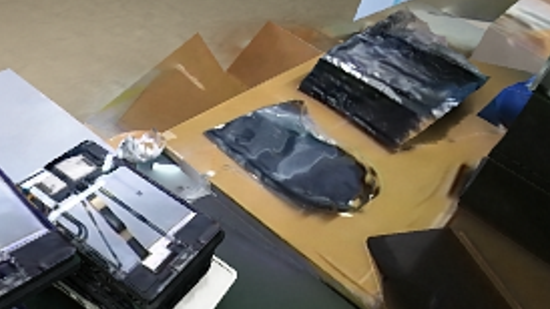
- I need to know if the dark flat panel at <444, 295> is closer than 87 inches to the camera. Answer yes or no.
- Yes.
- I need to know if the crumpled white wad at <147, 149> is closer than 10 inches to the camera. Answer yes or no.
- No.
- I need to know if pixel <518, 257> is closer than 25 inches to the camera. Answer yes or no.
- No.
